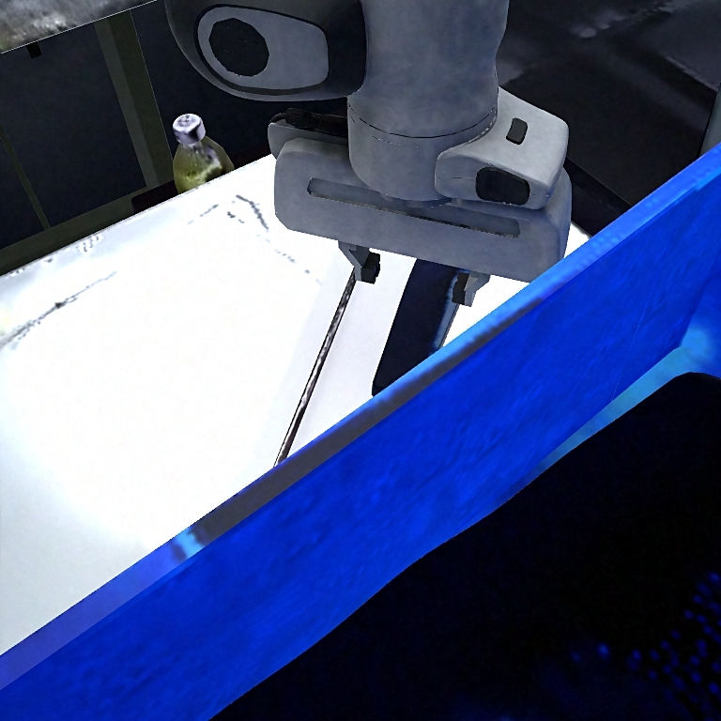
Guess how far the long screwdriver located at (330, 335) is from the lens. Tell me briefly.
I'd say 62.7 centimeters.
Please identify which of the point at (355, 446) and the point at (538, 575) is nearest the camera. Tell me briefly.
The nearer one is the point at (355, 446).
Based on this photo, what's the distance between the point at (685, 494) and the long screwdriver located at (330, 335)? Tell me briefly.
About 27.6 centimeters.
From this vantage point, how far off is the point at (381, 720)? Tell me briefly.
About 40.2 centimeters from the camera.
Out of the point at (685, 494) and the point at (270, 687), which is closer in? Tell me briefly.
Should be the point at (270, 687).
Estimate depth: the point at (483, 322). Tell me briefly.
Its depth is about 39.4 centimeters.
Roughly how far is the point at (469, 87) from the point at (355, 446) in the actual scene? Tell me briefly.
Close to 20.9 centimeters.
